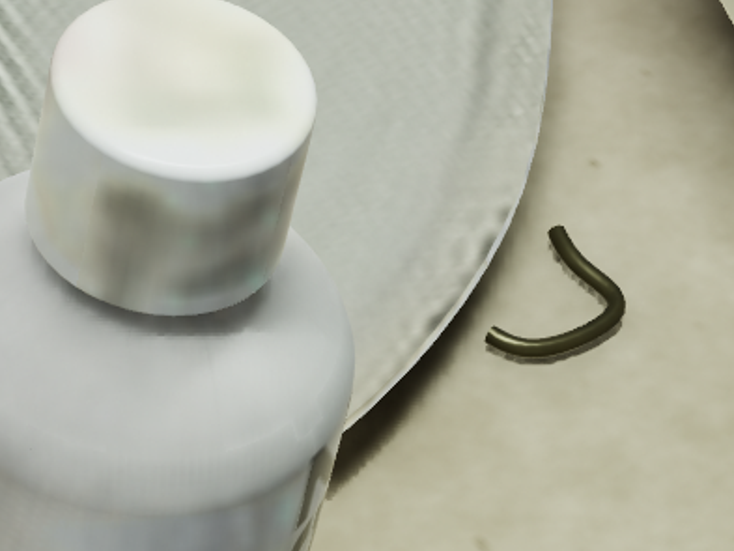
Depth-wise, how much farther is the spot at (454, 286) than the spot at (312, 94)?
0.212 m.
Could you check which is nearer to the camera, the small hook @ (585, 271) or the spot at (208, 129)?
The spot at (208, 129).
From the viewpoint of this shot, is the spot at (275, 279) under 0.9 m away? (yes/no)
Yes.
Checking: how far is the spot at (460, 165) from my camera right now?
0.740 m.
Depth reading at the spot at (378, 236)?
0.724 m.
